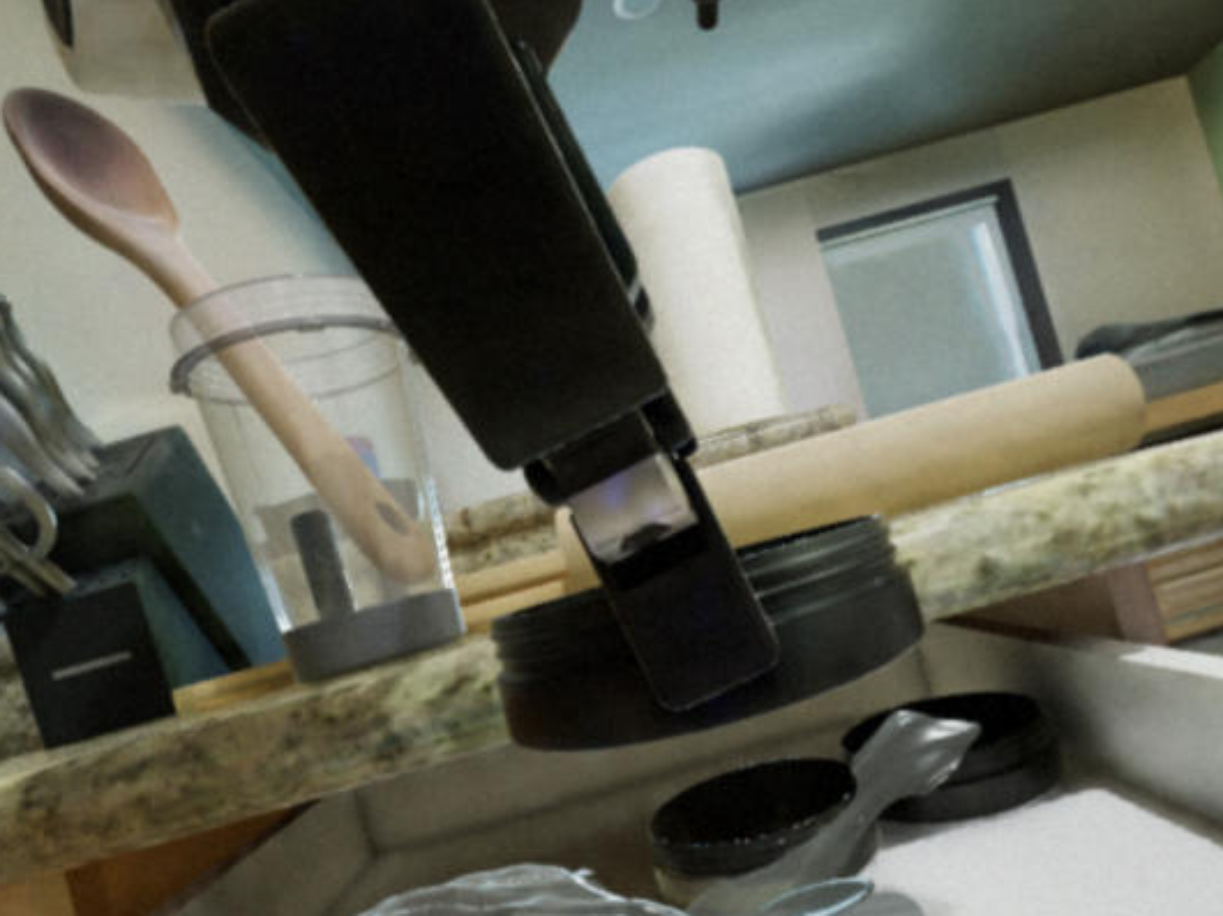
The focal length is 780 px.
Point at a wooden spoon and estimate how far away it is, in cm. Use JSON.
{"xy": [93, 169], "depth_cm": 40.0}
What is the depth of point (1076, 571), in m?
0.286
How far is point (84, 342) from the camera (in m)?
1.582
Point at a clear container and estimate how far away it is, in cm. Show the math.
Position in the image: (326, 441)
Edge pixels: (233, 500), (424, 436)
Span in the image = √((424 − 233)² + (500 − 436)²) = 201 px
Physical span ≈ 8.1 cm
Depth = focal length × physical span ÷ span in the image = 780 × 8.1 ÷ 201 = 31.4 cm
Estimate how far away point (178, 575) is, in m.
0.574
